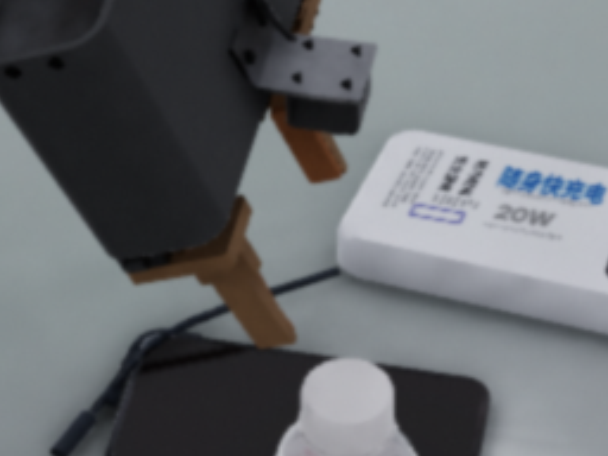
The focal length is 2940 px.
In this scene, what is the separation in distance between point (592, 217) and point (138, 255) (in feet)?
1.404

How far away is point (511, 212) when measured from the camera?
1.313m

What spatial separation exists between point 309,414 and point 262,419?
0.211m

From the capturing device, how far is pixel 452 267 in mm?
1295

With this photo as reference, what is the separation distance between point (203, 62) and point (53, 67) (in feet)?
0.211

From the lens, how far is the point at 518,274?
1288 millimetres

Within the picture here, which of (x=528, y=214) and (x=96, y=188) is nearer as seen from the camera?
(x=96, y=188)

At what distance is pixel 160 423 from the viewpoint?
4.099 feet

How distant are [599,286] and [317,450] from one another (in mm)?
269

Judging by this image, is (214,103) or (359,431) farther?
(359,431)

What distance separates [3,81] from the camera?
878 mm

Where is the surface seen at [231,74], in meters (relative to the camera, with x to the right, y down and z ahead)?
(-0.023, -0.049, 0.934)

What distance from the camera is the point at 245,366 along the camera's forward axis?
127.2 centimetres

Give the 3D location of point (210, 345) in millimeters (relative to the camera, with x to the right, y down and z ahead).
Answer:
(-41, 51, 1280)

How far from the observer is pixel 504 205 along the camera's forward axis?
1316 millimetres

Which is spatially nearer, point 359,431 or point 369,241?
point 359,431

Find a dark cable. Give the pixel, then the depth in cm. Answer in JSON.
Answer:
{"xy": [129, 362], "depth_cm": 126.8}

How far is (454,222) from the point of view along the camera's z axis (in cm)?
130.9
